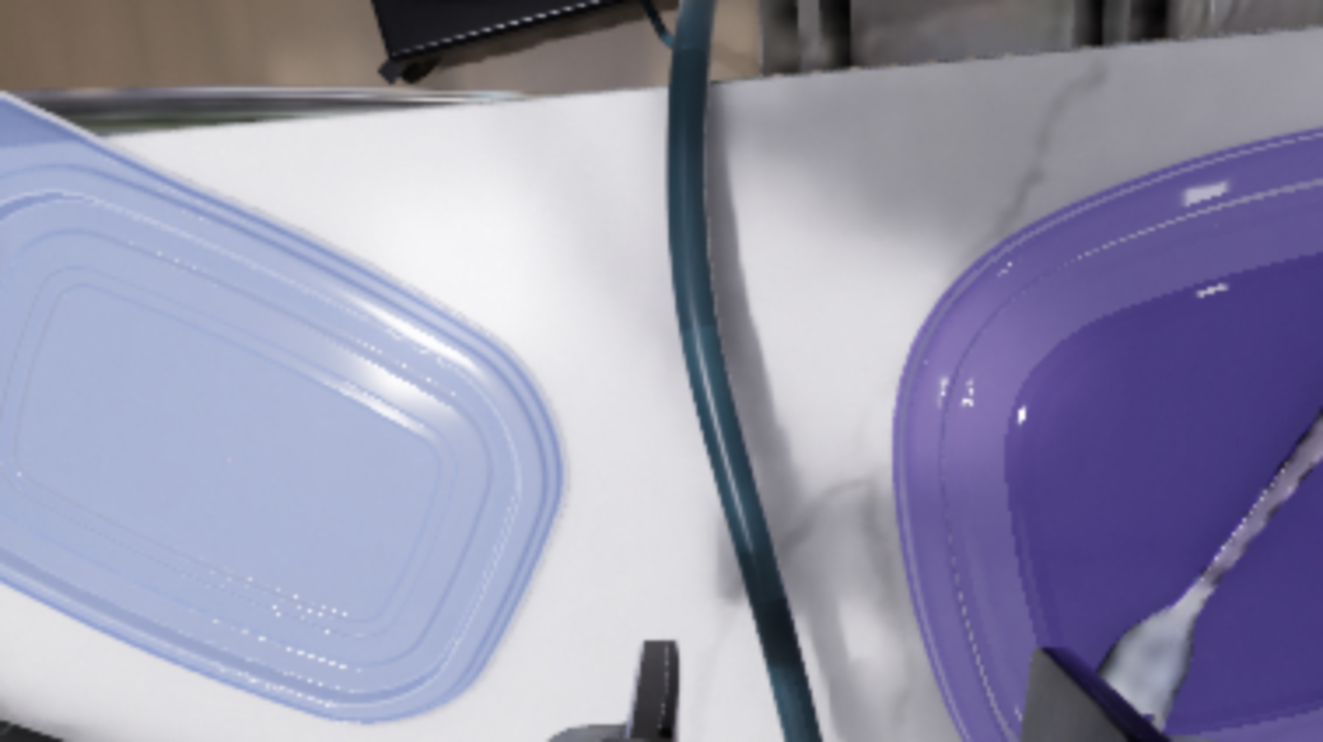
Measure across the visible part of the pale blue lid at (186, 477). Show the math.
True span ≈ 11.6 cm
Opposite edges: (112, 639), (301, 227)
Apparent span = √((301 - 112)² + (639 - 227)²) = 453 px
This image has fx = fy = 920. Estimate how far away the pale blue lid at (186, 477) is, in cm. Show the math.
Depth = focal length × true span / apparent span = 920 × 11.6 / 453 = 23.6 cm
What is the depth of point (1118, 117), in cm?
20.7
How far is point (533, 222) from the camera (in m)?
0.216
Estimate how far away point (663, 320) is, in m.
0.221
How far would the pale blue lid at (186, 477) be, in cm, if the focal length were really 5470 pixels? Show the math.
Depth = focal length × true span / apparent span = 5470 × 11.6 / 453 = 140.1 cm
